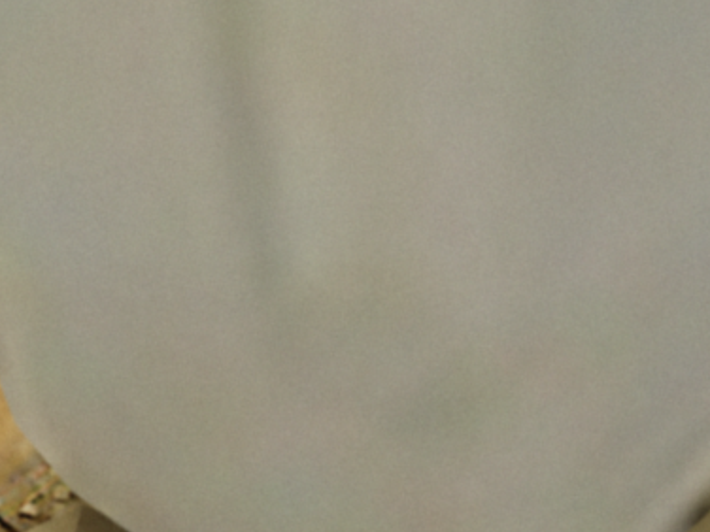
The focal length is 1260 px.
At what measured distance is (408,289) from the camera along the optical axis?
0.069m

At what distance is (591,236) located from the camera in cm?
6.7

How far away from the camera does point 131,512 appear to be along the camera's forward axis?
0.252 ft

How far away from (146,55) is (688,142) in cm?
2.8

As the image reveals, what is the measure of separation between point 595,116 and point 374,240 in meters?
0.013

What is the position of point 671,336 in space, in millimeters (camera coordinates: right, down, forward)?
(18, 4, 70)

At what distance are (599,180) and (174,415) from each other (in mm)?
28

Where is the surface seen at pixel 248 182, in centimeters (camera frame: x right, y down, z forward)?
(-0.5, -0.4, 6.5)

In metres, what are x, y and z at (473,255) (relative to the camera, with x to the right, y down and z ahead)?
(0.006, -0.001, 0.067)

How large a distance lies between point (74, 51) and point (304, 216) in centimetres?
1.4

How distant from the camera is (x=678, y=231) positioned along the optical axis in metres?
0.067

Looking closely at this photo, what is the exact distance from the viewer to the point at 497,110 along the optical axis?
6.3 cm

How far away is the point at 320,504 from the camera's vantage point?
0.076 meters

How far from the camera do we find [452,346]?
70 mm

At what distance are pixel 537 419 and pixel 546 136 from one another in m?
0.018

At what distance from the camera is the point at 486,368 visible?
0.071m

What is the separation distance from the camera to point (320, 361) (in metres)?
0.071

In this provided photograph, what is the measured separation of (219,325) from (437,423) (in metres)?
0.014
